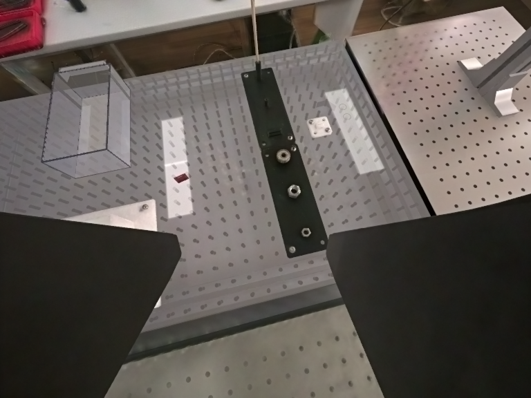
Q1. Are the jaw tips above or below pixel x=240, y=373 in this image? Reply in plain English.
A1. In the image, the jaw tips are above pixel x=240, y=373.

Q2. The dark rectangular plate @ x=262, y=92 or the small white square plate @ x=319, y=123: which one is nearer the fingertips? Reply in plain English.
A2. Checking the dark rectangular plate @ x=262, y=92 against the small white square plate @ x=319, y=123, the one nearer my gripper is the small white square plate.

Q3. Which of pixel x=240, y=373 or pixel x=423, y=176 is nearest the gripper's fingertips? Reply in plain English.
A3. If you compare pixel x=240, y=373 and pixel x=423, y=176, the one nearest the gripper jaws is pixel x=240, y=373.

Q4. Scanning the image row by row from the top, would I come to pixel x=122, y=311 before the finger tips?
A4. No.

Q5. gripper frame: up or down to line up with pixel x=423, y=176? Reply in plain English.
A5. For pointing at pixel x=423, y=176, the required vertical shift in gripper coordinates is down.

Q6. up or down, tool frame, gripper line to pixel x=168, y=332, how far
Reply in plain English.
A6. To line the gripper up with pixel x=168, y=332 in its own frame, it must move 300 mm down.

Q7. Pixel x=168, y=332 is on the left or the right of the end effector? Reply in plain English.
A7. Relative to the end effector, pixel x=168, y=332 falls on the left.

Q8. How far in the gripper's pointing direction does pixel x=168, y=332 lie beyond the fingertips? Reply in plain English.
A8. In the gripper's forward direction, the gap from the tips to pixel x=168, y=332 measures 123 mm.

